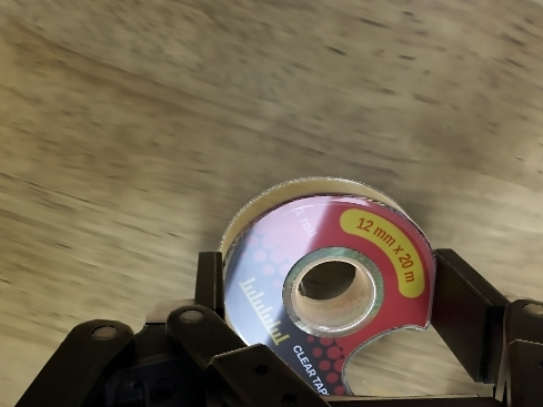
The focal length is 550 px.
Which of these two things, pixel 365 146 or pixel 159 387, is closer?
pixel 159 387

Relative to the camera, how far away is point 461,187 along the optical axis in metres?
0.186

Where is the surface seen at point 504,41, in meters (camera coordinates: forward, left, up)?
(0.172, -0.069, 0.049)

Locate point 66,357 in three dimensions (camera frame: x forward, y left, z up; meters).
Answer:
(0.103, 0.040, -0.030)

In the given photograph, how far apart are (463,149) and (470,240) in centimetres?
3.2

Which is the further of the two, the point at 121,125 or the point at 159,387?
the point at 121,125

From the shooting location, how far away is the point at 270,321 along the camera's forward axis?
0.536 ft

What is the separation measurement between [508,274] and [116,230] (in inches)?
5.30

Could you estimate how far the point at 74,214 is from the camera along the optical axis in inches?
6.94

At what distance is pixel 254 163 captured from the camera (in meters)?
0.177

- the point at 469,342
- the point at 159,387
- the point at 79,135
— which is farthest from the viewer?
the point at 79,135

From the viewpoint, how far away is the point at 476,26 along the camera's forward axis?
0.170 meters

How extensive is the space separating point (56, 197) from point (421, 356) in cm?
14.1

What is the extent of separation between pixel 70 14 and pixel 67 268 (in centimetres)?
8.4

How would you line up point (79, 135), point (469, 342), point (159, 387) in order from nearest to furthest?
point (159, 387) → point (469, 342) → point (79, 135)

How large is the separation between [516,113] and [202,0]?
4.06 inches

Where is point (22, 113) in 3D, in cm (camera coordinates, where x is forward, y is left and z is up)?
(16.4, 7.8, 2.8)

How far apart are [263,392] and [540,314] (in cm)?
7.0

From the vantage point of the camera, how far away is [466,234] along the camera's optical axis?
0.191 m

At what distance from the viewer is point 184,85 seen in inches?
6.57

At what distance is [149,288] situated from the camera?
187mm

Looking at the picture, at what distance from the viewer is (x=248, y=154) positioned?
0.175 meters

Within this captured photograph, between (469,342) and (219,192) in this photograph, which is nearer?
(469,342)
